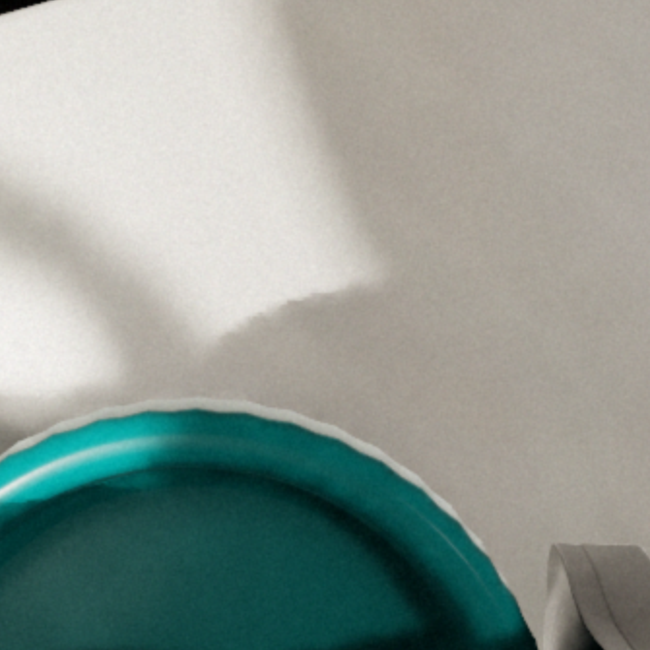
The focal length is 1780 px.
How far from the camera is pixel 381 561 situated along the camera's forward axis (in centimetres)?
12.8

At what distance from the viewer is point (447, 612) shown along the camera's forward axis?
0.126 m

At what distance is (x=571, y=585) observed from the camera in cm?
12.4

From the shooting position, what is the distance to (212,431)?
120 mm

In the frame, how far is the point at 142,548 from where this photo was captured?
0.128 meters
